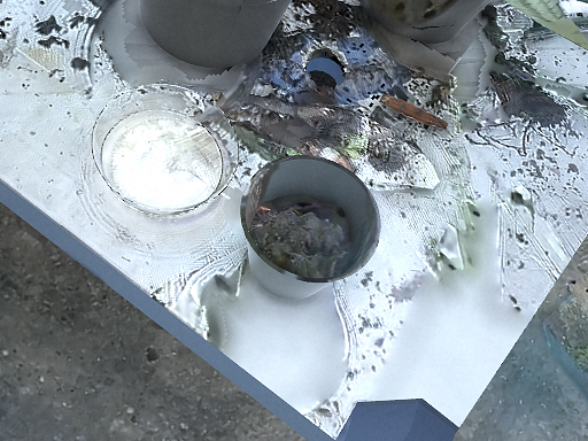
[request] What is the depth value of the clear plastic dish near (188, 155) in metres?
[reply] 1.2
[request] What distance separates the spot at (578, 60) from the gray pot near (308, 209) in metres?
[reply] 0.4
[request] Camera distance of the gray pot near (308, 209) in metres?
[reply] 1.1
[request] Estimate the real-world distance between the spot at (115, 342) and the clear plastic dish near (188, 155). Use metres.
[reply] 0.6
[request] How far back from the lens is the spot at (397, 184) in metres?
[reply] 1.2
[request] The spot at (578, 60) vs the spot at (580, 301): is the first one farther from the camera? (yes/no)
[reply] No.
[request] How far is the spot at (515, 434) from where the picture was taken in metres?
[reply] 1.8
